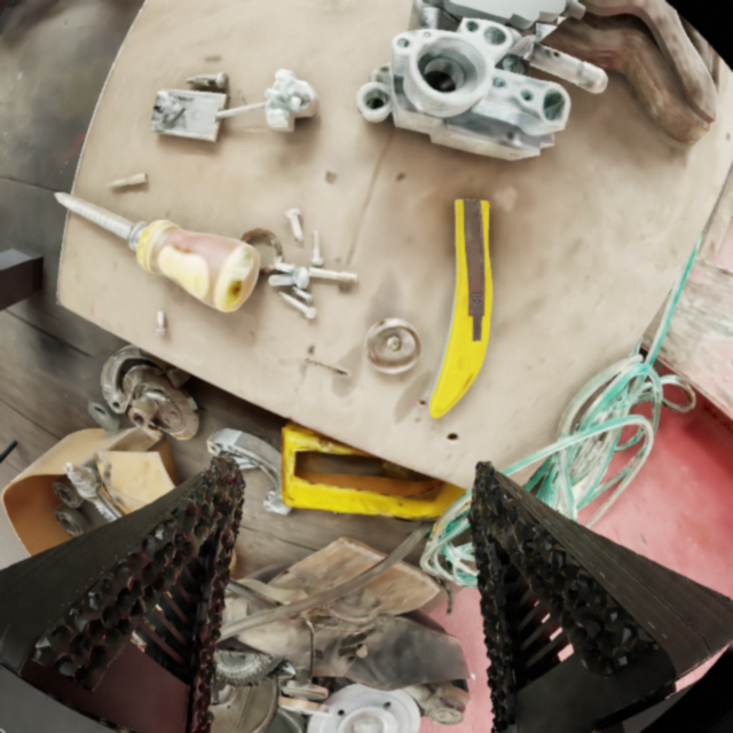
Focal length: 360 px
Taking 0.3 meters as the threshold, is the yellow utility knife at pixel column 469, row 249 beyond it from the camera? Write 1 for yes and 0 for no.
0
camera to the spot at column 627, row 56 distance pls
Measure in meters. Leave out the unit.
0.092
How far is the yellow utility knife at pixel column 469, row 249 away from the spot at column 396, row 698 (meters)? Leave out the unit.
0.449
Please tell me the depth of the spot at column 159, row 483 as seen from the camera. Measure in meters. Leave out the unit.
0.251
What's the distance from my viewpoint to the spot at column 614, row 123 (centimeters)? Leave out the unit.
12.2
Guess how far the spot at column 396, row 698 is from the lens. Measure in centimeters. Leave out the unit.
28.8
